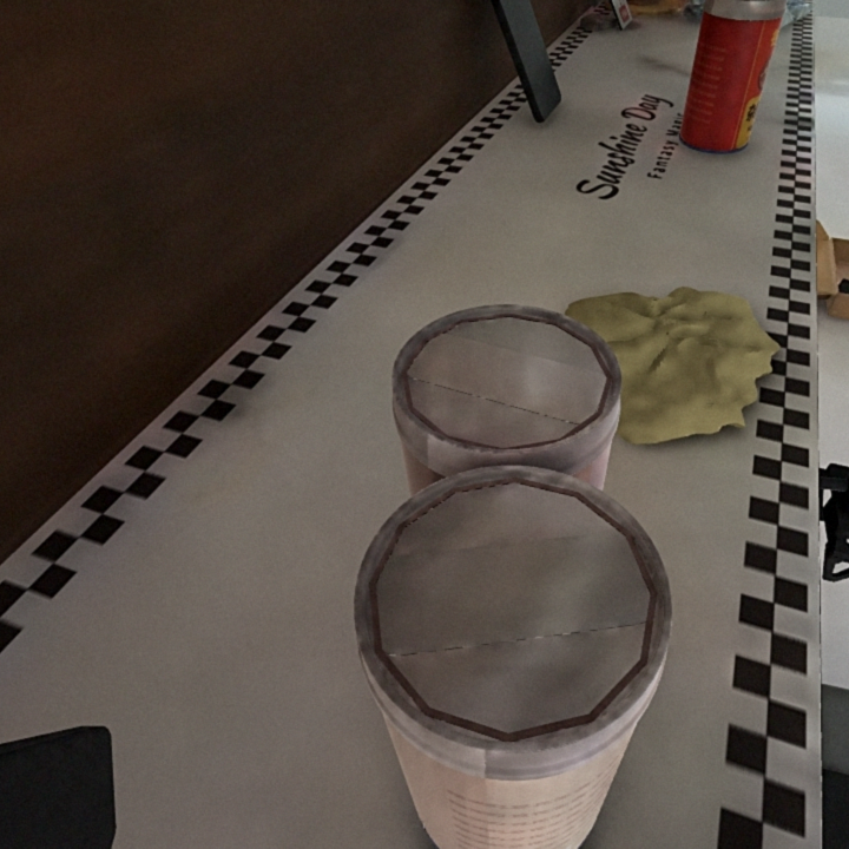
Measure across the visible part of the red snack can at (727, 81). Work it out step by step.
True size ≈ 6.3 cm
Edges: (691, 74), (762, 88)
Size in pixels = sqrt((762 - 691)^2 + (88 - 74)^2) = 72 px
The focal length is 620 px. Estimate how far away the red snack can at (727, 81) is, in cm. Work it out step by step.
Distance = focal length * true size / size in pixels = 620 * 6.3 / 72 = 54.2 cm
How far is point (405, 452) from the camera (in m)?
0.179
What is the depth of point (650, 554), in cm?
13.3
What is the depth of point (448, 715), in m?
0.111
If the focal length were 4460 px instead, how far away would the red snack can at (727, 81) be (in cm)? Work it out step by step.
Distance = focal length * true size / size in pixels = 4460 * 6.3 / 72 = 390.2 cm
